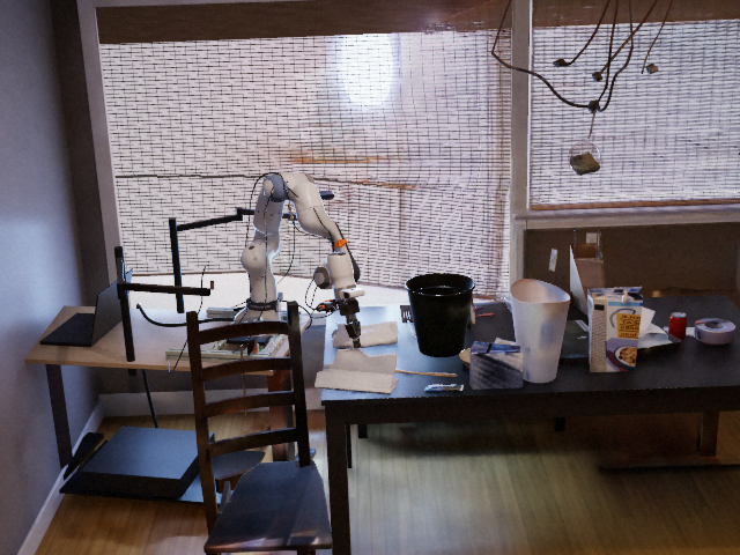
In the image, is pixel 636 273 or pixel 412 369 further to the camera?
pixel 636 273

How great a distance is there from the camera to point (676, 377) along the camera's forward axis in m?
3.843

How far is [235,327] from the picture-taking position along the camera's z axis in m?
3.854

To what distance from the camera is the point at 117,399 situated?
5382 millimetres

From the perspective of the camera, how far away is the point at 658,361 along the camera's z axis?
3987 mm

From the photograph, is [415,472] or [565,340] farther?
[415,472]

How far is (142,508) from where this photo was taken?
455.0 cm

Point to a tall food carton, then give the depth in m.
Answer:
(621, 327), 3.845 m

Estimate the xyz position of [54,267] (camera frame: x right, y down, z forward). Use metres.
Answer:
(-1.403, -0.044, 4.699)

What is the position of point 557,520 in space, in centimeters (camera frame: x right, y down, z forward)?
(77.4, 100.3, 434.8)

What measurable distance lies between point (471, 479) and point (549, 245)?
123.4cm

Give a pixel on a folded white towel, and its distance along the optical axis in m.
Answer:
(375, 333), 4.205 m

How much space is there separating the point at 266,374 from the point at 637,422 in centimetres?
206.3

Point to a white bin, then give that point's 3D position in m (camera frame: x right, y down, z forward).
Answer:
(539, 310), at (0.592, 0.115, 3.690)

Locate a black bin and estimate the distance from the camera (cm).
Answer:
[433, 315], 400.4 cm

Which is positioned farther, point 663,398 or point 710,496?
point 710,496

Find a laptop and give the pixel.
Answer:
[110, 315]

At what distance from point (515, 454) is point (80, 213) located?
2.364m

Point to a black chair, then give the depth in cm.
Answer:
[297,505], 366.4 cm

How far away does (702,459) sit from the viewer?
4.795 metres

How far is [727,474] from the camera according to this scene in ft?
15.288

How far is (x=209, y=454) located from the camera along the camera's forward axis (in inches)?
150.91

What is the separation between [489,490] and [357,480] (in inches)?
23.17
